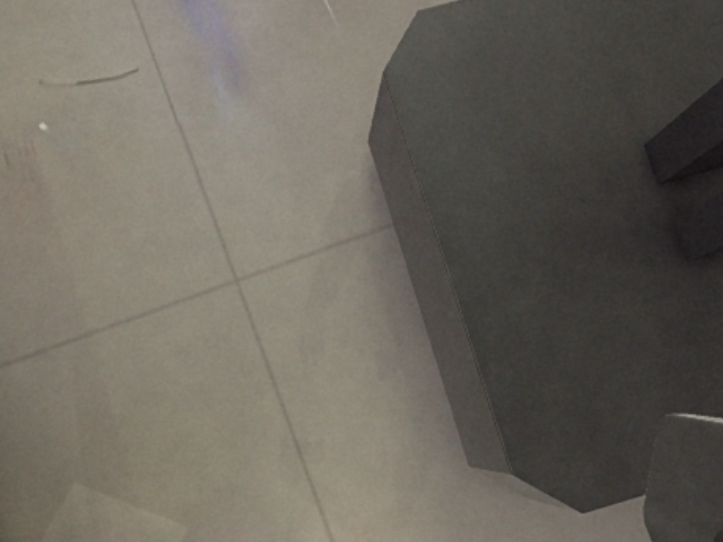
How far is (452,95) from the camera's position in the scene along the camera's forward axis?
898 millimetres

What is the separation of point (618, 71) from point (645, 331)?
307 mm

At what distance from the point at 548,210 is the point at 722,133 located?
0.615 ft

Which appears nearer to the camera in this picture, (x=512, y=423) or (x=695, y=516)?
(x=695, y=516)

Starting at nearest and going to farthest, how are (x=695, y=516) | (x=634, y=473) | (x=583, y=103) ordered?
(x=695, y=516)
(x=634, y=473)
(x=583, y=103)

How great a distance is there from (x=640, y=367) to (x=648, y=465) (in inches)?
4.20

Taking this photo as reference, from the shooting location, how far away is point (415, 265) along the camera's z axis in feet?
3.305

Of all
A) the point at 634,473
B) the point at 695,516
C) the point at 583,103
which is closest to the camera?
the point at 695,516

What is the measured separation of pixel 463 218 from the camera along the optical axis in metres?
0.866

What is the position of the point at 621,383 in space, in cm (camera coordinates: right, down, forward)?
(28.6, 12.6, 83.9)

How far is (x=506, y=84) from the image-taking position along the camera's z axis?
90.6 centimetres

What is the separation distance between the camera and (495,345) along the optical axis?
2.746ft

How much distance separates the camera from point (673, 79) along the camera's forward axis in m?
0.923

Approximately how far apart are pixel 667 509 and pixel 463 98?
848 mm

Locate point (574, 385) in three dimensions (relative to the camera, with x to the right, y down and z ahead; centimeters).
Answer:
(23.4, 12.8, 83.4)

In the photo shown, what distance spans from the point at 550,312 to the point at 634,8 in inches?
15.04

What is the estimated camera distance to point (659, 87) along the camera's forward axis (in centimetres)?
92.0

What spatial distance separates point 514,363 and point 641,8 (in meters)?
0.453

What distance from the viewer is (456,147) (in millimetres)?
884

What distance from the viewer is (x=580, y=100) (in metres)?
0.909

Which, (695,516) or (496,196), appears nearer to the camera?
(695,516)

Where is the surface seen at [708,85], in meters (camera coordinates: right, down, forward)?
(0.402, -0.212, 0.925)

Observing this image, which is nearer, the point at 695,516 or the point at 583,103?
the point at 695,516
